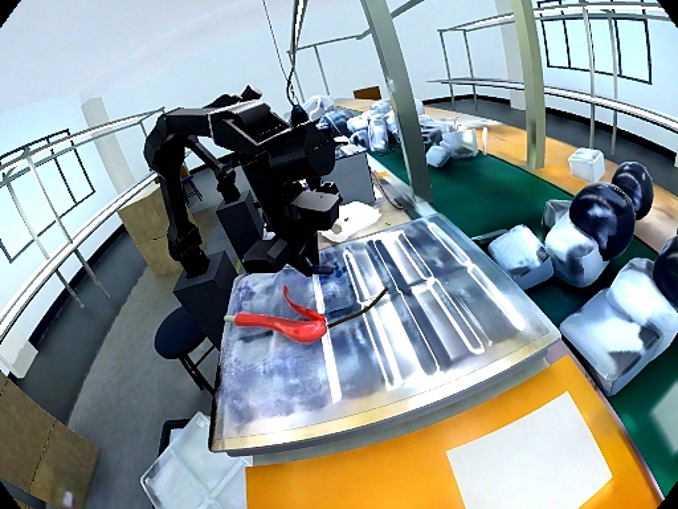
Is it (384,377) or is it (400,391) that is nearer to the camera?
(400,391)

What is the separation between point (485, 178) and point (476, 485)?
789mm

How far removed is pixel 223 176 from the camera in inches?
41.11

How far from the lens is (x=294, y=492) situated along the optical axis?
0.775 feet

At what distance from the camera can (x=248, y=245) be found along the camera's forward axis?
120.5cm

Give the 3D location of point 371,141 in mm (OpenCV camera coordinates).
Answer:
(148, -518, 1207)

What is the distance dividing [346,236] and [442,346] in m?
0.39

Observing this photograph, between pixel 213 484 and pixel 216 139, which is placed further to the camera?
pixel 213 484

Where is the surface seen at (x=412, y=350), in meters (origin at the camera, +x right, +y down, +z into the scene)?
(0.085, 0.111, 0.305)

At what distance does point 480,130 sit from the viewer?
3.840ft

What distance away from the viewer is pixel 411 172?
66.1cm

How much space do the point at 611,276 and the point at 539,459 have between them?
0.37 metres

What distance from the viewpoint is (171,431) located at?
72.3 centimetres

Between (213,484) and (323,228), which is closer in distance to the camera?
(323,228)

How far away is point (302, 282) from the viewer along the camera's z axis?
464mm

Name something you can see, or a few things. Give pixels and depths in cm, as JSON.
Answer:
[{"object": "stool", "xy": [183, 328], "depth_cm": 100.3}, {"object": "white box", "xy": [588, 171], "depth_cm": 55.7}]

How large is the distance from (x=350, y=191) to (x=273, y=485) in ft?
2.19

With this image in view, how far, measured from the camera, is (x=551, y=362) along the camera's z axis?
0.28 metres
